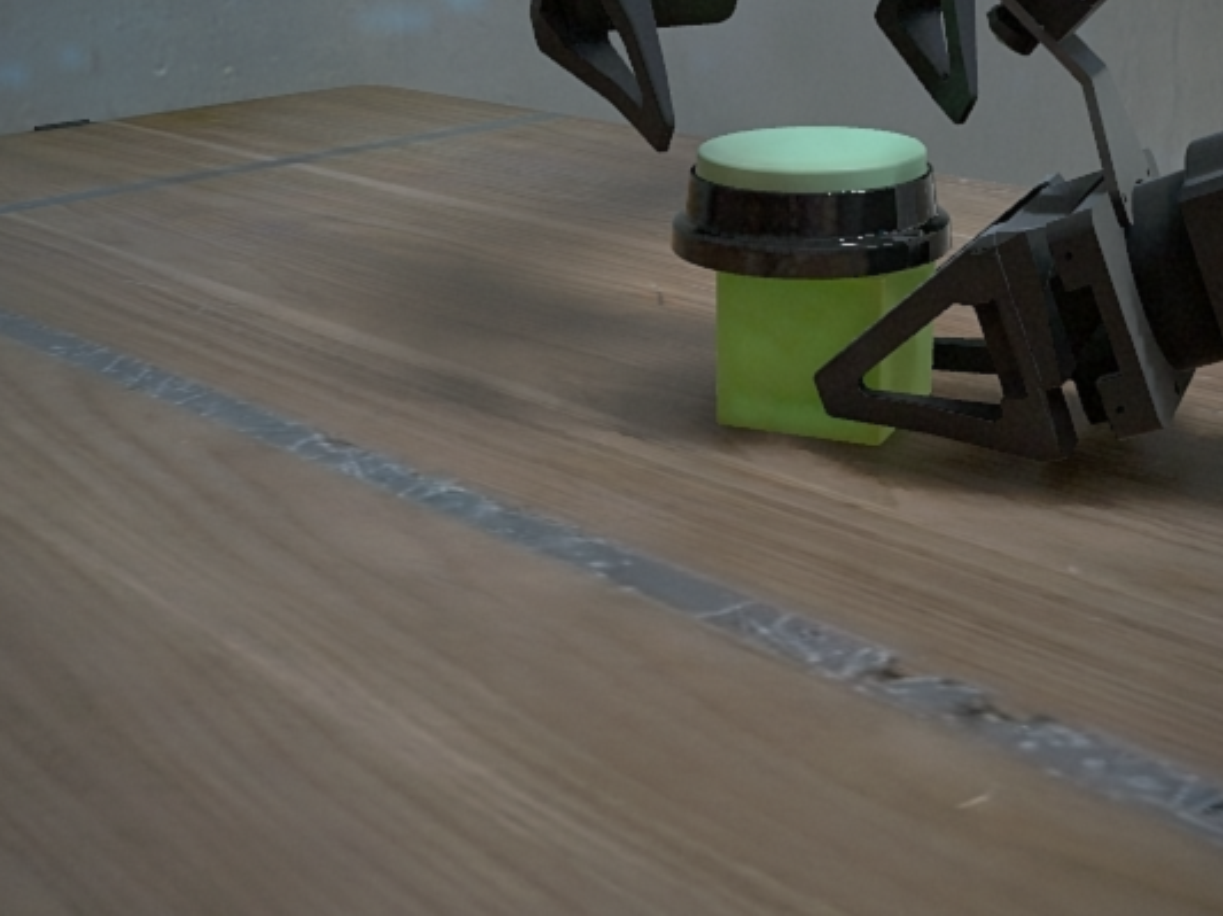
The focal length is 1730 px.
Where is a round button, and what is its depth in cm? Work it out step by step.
Position in the image: (891, 207)
Edges: (686, 203), (935, 203)
Size in the image = 935 - 686 = 249 px
Actual size: about 7.6 cm
Distance = focal length * actual size / size in the image = 1730 * 7.6 / 249 = 52.8 cm
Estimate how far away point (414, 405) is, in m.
0.58
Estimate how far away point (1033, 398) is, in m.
0.48
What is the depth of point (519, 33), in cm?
137.7
